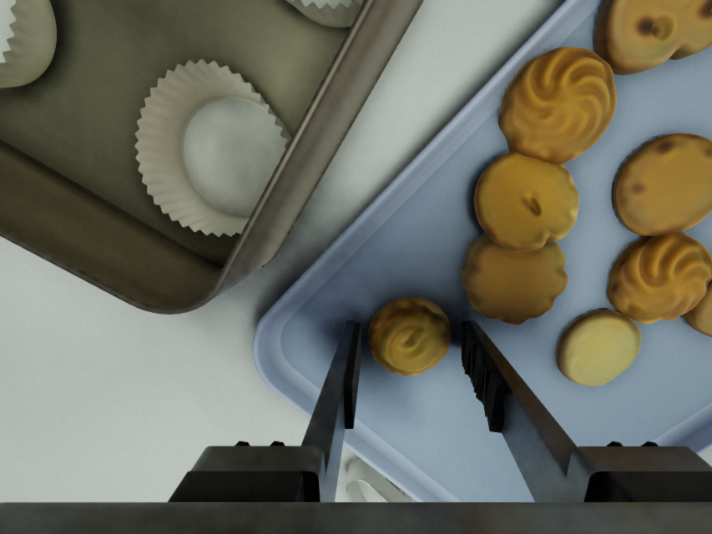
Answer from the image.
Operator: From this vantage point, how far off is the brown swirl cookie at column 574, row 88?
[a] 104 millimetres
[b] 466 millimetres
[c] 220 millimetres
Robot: [a]
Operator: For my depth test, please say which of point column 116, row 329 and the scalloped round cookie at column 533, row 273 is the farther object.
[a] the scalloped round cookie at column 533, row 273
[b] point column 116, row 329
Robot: [b]
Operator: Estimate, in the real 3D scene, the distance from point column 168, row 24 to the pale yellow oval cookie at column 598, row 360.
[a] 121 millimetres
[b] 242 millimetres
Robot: [b]
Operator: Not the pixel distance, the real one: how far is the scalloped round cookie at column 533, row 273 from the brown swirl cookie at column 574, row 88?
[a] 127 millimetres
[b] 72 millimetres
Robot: [b]
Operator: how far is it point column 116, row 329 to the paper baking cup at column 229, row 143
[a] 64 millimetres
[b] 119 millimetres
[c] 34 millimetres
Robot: [b]
